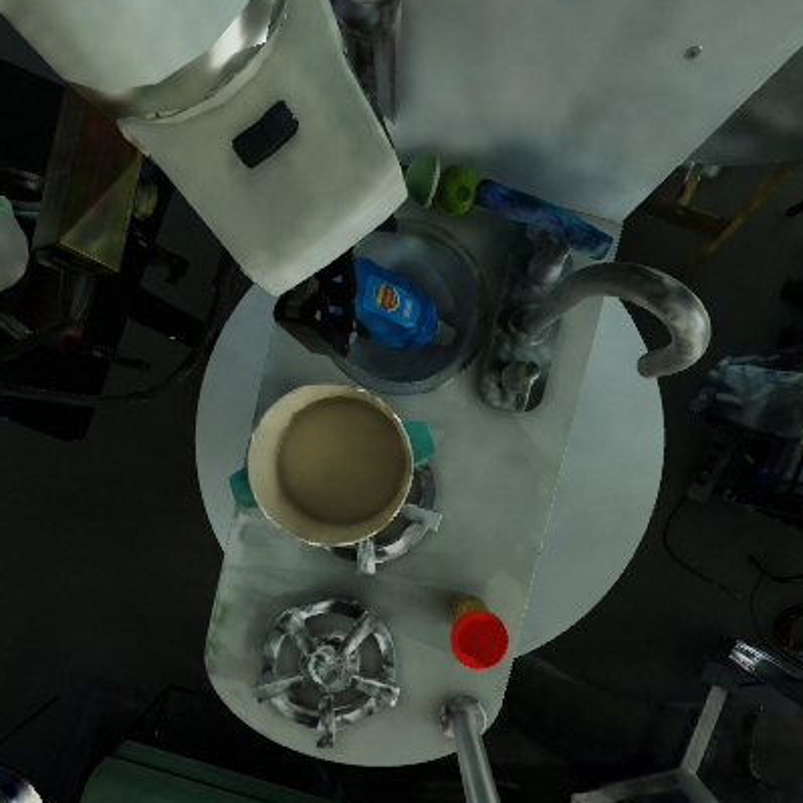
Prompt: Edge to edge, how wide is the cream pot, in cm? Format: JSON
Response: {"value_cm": 12.7}

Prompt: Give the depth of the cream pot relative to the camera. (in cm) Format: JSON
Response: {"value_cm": 34.8}

